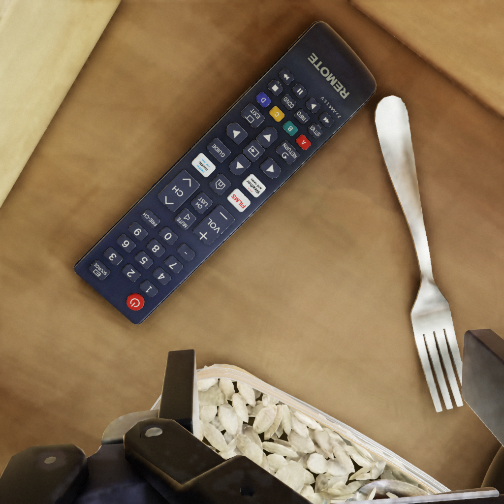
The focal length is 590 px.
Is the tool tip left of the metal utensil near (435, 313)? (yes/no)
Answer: yes
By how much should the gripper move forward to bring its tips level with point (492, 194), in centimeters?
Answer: approximately 14.2 cm
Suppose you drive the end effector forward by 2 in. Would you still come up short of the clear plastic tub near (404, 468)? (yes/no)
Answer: yes
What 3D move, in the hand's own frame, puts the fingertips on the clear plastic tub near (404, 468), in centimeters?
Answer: 5.5 cm to the right, 9.2 cm down, 7.4 cm forward
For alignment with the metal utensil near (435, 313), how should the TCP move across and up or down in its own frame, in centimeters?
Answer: 9.1 cm to the right, 4.2 cm down
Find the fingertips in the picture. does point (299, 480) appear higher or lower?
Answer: lower
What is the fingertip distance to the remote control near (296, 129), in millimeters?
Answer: approximately 135 mm
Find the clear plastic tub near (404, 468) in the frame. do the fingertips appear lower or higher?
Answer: higher
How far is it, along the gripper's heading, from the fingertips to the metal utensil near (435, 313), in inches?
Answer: approximately 5.5 in
